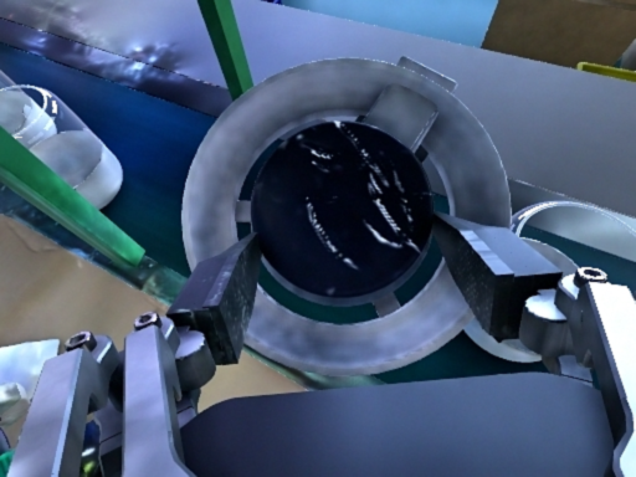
> From the camera, how far is the lid fitting @ (327, 198)? Measure in cm.
13.0 centimeters
> Figure out whether the point at (160, 107) or the point at (425, 345) is nearer the camera.
The point at (425, 345)
> Does the point at (250, 10) lie farther from the camera than the point at (118, 93)?
Yep
> The point at (507, 209) and the point at (181, 273): how much farther off is the second one? Measure in cm.
44.9 centimeters
